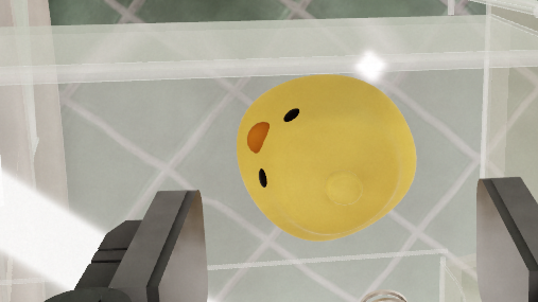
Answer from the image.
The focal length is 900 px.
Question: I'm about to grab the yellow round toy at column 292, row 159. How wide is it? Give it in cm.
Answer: 3.7 cm

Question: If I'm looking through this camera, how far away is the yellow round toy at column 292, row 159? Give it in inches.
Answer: 7.1 in

